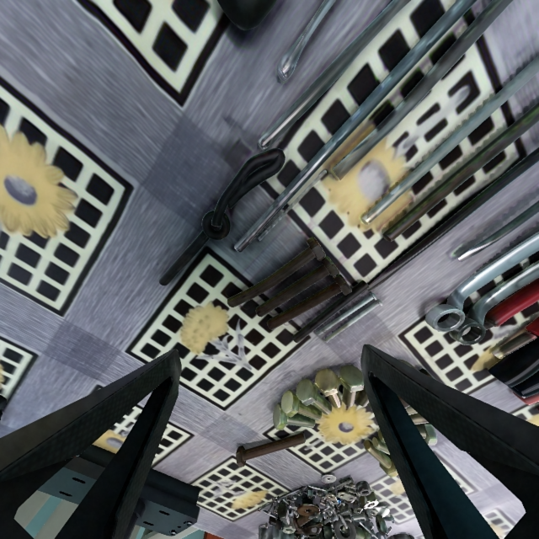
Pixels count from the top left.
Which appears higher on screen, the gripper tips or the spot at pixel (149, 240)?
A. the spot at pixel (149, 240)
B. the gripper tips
A
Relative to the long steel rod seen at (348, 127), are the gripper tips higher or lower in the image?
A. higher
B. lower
B
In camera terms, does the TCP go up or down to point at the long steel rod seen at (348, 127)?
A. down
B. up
B
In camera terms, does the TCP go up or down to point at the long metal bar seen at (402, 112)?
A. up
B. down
A
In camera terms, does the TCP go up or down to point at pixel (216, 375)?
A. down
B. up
A
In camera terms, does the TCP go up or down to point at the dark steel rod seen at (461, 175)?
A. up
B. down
A
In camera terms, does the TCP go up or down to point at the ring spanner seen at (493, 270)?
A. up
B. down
A
